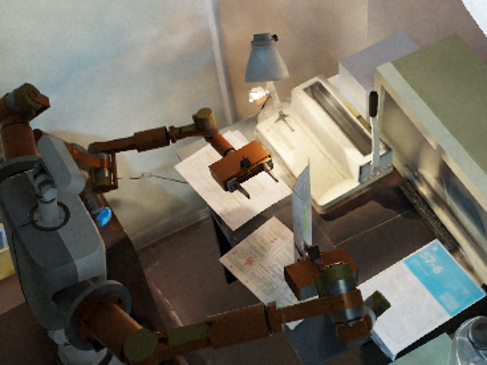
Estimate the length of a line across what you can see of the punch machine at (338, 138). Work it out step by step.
Real size ≈ 37.7 cm
Endpoints: (296, 87), (373, 181)
Size in pixels = √((373 - 296)² + (181 - 87)²) = 122 px
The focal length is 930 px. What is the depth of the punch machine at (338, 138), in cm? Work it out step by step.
Distance = focal length × real size / size in pixels = 930 × 37.7 / 122 = 287.4 cm
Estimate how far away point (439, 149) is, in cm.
239.7
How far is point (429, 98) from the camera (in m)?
2.48
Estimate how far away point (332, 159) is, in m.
2.71
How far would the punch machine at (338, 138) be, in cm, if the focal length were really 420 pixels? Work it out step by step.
Distance = focal length × real size / size in pixels = 420 × 37.7 / 122 = 129.8 cm
